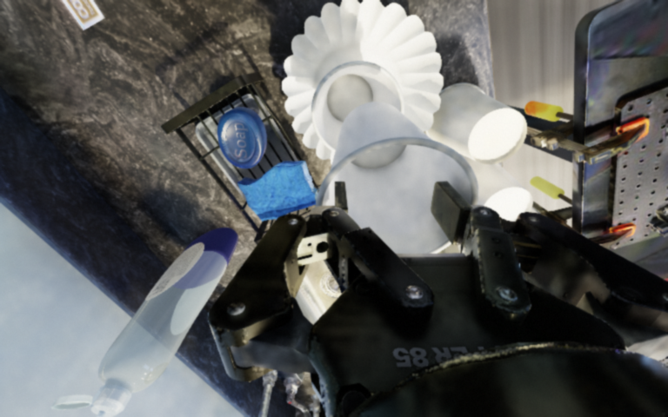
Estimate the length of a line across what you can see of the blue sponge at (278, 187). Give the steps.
Physical size ~ 6.7 cm
Opposite edges: (270, 168), (289, 212)
Size in the image = sqrt((289 - 270)**2 + (212 - 168)**2) = 48 px
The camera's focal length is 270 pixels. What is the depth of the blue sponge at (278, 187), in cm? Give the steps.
Depth = focal length * physical size / size in the image = 270 * 6.7 / 48 = 37.7 cm
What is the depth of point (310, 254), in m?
0.12
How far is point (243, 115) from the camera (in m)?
0.31
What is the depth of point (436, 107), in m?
0.31
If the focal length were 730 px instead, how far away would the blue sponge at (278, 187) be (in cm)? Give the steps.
Depth = focal length * physical size / size in the image = 730 * 6.7 / 48 = 101.9 cm
